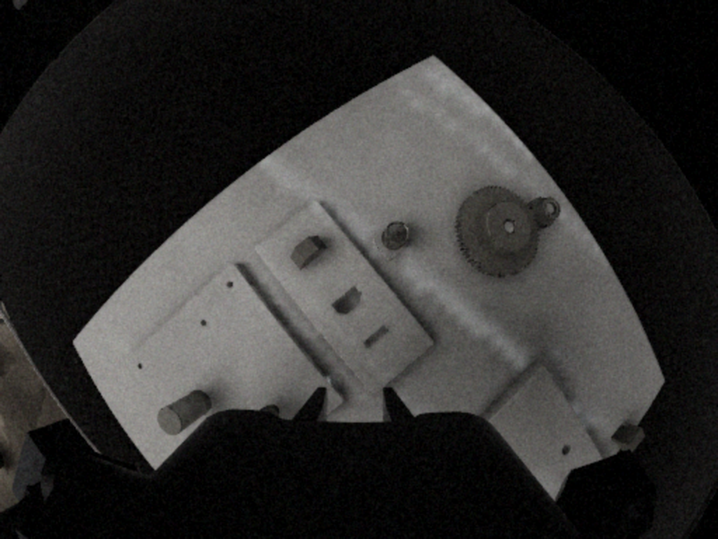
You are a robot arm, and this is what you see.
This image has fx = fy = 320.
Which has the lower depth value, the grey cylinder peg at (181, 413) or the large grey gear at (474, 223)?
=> the grey cylinder peg
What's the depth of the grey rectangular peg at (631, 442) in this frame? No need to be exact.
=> 7 inches
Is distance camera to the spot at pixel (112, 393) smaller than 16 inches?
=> yep
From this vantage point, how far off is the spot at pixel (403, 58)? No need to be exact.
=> 9 inches
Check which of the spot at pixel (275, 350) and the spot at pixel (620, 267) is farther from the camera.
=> the spot at pixel (620, 267)
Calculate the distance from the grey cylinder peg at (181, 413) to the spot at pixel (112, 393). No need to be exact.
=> 4 inches
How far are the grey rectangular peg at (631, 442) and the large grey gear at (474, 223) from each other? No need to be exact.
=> 9 inches
